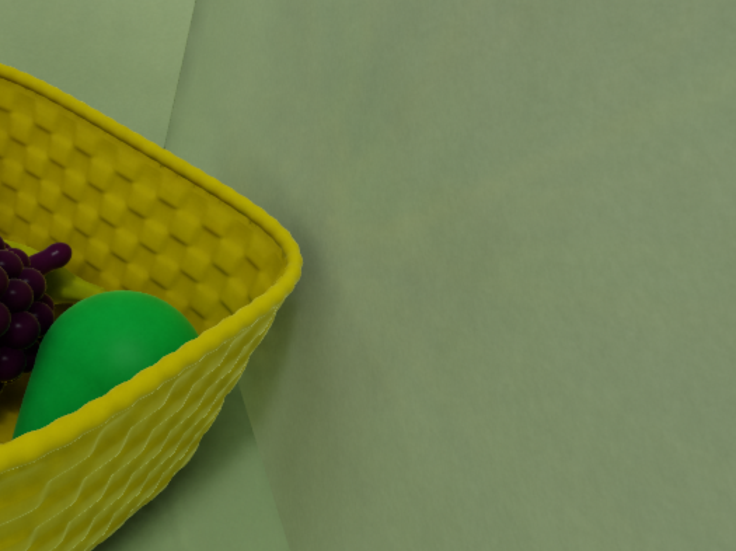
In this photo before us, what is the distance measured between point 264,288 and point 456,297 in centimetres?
10.1

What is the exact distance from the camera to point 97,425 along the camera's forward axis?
0.162 metres

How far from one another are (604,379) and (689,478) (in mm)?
24

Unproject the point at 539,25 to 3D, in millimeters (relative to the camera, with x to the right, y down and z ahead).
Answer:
(40, -60, 168)

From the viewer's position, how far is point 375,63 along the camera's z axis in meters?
0.238

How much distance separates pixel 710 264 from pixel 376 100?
13.5 cm

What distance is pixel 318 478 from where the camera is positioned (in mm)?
255

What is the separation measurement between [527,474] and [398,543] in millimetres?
61

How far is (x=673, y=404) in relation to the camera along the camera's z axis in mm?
132

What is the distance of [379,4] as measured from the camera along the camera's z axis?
0.238 m

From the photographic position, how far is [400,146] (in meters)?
0.220

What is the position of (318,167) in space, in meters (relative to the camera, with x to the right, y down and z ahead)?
(-0.020, -0.044, 0.273)

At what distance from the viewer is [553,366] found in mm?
158

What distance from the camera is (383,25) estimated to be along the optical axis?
23.4cm

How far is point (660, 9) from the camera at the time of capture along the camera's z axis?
5.44 inches

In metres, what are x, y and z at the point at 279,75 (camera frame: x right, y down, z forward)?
(-0.042, -0.095, 0.319)

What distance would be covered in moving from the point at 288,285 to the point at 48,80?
1.106 feet
